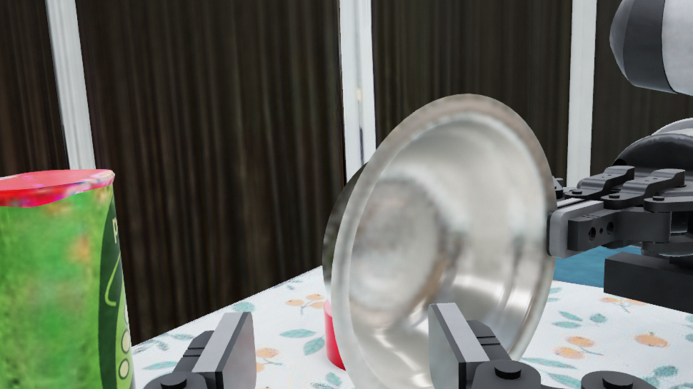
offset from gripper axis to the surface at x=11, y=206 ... 0.15 meters to the left, then 0.02 meters up
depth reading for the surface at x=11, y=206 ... 0.25 meters
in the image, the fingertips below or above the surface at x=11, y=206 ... below
